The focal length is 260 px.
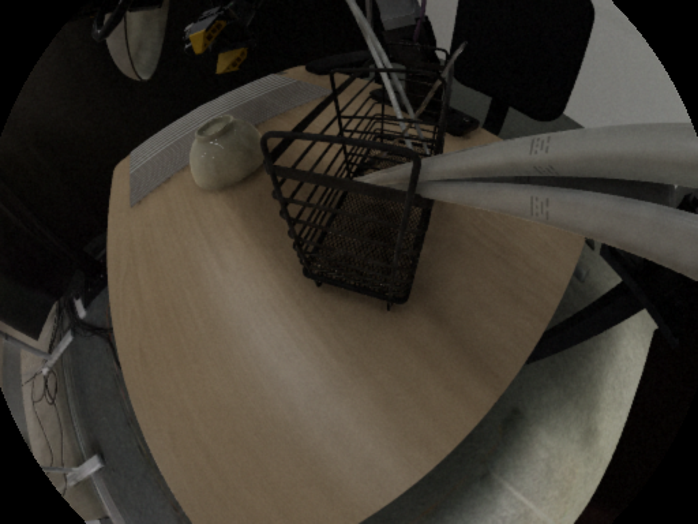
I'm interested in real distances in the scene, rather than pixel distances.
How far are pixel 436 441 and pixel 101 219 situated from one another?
5.673ft

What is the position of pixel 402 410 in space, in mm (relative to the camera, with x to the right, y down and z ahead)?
(39, 106, 160)

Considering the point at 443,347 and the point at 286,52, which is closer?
the point at 443,347

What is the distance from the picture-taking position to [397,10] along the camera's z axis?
22.3 centimetres

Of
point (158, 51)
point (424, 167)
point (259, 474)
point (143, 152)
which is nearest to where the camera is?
point (424, 167)

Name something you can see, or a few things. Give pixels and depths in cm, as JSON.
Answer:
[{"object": "white chopstick", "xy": [608, 223], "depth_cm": 2.1}, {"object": "grey striped placemat", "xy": [158, 164], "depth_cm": 36.6}, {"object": "black wire basket", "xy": [306, 175], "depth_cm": 10.1}, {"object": "round ceramic container", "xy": [235, 157], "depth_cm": 28.0}]

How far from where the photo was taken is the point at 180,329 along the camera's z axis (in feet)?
0.662

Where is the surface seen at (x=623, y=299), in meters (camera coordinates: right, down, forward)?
(0.398, 0.054, 0.211)

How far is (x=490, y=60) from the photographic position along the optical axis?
21.41 inches

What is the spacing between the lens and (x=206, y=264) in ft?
0.782

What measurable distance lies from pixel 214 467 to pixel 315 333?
0.481 feet

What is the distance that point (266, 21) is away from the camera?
958 millimetres

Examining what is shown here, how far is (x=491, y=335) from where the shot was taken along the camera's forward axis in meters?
0.182

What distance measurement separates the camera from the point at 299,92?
0.451m

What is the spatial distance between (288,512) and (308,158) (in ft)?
1.226

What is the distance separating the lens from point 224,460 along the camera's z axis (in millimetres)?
141

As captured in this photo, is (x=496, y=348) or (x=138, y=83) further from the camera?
(x=138, y=83)

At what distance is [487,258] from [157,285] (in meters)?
0.347
